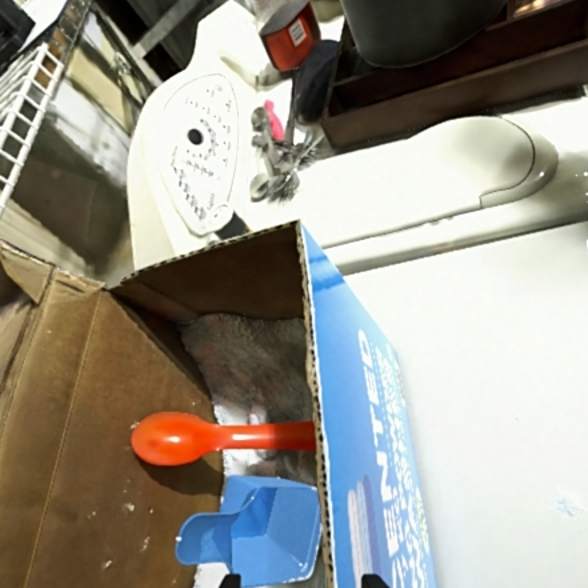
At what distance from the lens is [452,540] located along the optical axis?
11.63 inches

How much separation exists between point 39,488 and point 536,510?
343 millimetres

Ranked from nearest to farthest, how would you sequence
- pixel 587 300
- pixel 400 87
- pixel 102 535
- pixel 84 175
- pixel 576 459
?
pixel 102 535
pixel 576 459
pixel 587 300
pixel 400 87
pixel 84 175

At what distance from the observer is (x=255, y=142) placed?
2.052ft

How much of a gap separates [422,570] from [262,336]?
18.9cm

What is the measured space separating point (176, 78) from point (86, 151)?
0.329 metres

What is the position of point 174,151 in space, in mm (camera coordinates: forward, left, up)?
(518, 188, 218)

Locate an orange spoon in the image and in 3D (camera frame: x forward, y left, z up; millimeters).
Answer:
(171, 439), at (241, 90, -105)

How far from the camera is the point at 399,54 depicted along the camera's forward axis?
43.9cm

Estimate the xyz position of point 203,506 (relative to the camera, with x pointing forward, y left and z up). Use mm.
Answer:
(280, 78, -177)

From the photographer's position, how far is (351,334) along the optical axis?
20.3 cm

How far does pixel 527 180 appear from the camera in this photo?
1.242 ft

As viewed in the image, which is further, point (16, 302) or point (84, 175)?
point (84, 175)

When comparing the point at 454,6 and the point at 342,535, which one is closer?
the point at 342,535

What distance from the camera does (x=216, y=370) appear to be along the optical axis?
31.4cm

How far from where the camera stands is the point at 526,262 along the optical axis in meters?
0.361

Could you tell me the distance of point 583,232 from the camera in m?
0.351

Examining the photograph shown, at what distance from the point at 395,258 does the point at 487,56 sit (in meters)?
0.268
